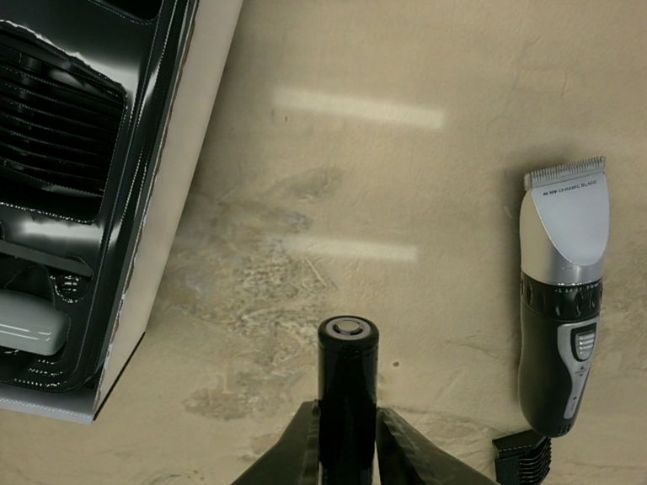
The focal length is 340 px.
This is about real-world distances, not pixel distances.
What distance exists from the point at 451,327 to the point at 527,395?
6.7cm

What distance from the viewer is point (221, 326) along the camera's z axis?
0.659ft

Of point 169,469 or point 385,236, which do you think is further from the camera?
point 169,469

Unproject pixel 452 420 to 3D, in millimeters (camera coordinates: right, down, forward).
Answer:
(93, 128, 247)

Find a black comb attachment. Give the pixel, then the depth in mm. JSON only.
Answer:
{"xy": [19, 61], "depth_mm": 113}

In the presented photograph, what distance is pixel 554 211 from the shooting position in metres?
0.17

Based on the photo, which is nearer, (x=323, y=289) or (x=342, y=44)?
(x=342, y=44)

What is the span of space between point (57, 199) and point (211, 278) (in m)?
0.08

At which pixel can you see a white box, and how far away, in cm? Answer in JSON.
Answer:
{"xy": [174, 163], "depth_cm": 12.6}

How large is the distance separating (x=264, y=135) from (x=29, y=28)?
89 millimetres

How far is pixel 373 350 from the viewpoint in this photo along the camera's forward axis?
9.7 cm

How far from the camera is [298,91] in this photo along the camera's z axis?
0.16 meters

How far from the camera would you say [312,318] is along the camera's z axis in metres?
0.21

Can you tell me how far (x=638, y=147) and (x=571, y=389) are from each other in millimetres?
142

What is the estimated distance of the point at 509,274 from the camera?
212mm

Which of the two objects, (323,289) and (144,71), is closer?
(144,71)

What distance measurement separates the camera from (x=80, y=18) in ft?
0.33

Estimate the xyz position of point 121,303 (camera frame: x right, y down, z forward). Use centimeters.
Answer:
(-7.3, 2.2, 12.4)

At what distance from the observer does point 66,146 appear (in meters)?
0.12
